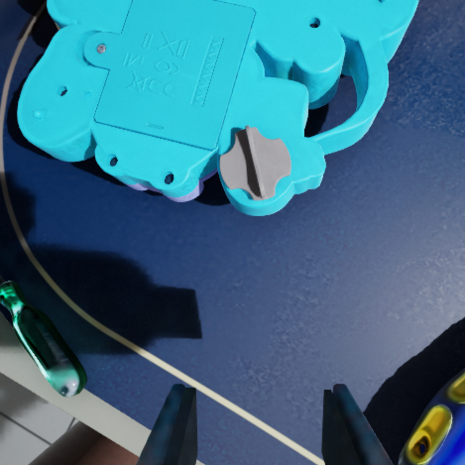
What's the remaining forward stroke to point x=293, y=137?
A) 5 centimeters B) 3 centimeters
A
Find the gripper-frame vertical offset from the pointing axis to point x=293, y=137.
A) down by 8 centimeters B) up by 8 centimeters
B
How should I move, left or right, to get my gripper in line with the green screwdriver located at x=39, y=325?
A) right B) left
B
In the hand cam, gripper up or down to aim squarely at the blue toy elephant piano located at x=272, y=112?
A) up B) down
A
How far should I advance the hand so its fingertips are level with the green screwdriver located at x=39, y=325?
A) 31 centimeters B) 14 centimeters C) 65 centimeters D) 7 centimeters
D
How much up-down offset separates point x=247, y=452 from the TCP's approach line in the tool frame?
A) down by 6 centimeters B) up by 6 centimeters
A
